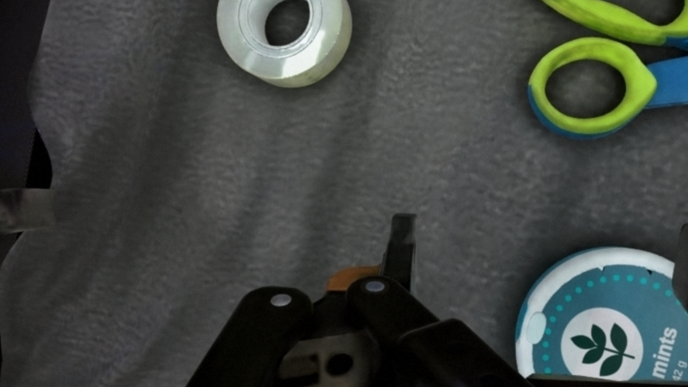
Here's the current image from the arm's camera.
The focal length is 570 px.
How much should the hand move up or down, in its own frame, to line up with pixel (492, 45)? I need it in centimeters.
4.4 centimeters up
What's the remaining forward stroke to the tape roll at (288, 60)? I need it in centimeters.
7.4 centimeters
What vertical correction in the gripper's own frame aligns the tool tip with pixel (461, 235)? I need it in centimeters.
3.1 centimeters down
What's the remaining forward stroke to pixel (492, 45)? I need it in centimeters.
9.1 centimeters
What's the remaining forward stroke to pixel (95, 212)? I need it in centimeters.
6.7 centimeters
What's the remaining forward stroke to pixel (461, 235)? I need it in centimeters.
6.3 centimeters
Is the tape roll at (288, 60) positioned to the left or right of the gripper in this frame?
left
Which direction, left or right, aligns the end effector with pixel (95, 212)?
left
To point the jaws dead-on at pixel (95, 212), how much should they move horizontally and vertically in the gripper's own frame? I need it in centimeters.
18.1 centimeters left; 2.6 centimeters down
